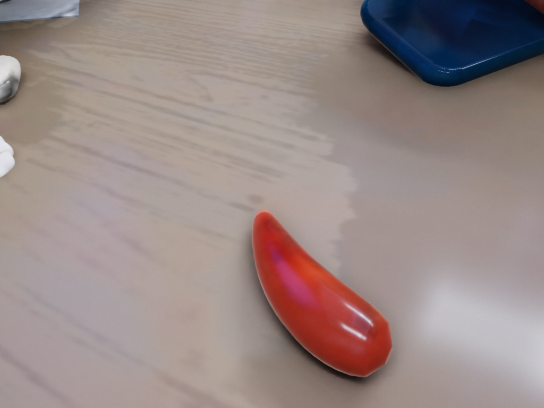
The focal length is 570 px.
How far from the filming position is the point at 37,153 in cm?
31.0

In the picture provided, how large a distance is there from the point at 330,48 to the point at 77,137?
0.587 ft

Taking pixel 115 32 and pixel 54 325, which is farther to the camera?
pixel 115 32

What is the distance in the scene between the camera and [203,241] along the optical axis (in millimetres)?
250

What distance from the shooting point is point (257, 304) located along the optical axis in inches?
8.70

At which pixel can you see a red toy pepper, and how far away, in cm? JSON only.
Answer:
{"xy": [338, 325], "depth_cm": 18.1}

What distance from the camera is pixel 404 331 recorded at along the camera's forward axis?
20.8 cm

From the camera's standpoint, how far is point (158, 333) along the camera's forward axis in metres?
0.21

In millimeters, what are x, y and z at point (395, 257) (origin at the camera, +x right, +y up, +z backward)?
(51, -22, -237)

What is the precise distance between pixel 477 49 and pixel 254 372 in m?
0.26

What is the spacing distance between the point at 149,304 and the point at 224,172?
0.288ft

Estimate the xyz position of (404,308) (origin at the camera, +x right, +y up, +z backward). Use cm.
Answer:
(5.0, -3.9, -21.6)

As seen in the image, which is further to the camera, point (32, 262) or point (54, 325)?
point (32, 262)

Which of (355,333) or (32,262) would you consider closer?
(355,333)

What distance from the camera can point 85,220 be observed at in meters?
0.27

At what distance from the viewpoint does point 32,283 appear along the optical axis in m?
0.24

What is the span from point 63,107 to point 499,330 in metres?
0.27

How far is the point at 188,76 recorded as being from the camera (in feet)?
1.22
